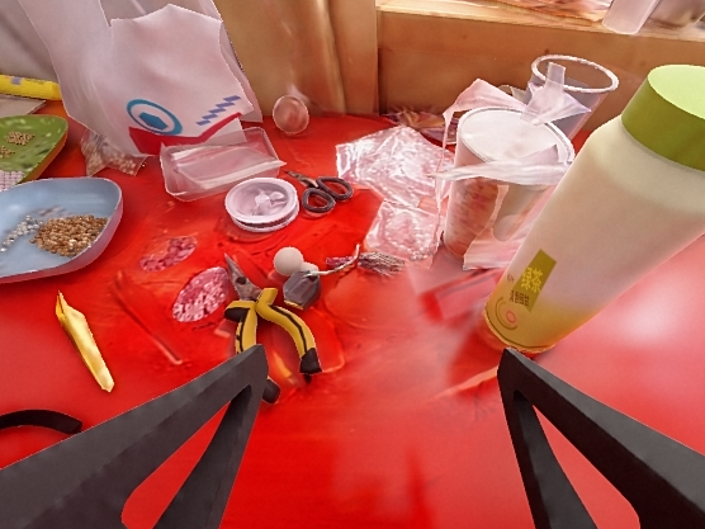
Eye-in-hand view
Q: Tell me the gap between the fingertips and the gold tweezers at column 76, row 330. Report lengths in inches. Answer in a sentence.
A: The gold tweezers at column 76, row 330 are 11.8 inches away.
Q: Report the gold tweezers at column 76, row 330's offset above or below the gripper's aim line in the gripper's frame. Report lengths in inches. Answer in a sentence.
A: It's 3.1 inches down in the gripper's frame.
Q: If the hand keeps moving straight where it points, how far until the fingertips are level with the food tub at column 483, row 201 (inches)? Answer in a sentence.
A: I'd say 6.4 inches.
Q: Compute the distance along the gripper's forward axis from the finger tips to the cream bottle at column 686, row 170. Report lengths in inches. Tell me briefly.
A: About 1.8 inches along the axis.
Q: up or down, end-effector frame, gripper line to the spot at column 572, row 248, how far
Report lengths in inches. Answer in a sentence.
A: The spot at column 572, row 248 is 0.6 inches up.
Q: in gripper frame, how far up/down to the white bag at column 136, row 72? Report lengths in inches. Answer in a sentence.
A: Move 4.6 inches up.
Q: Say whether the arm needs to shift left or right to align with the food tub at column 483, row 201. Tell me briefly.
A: Hmm, right.
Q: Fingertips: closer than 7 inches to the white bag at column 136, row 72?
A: No
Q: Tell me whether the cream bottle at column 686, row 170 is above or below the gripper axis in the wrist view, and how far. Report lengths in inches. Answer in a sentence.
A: The cream bottle at column 686, row 170 is 2.4 inches up.
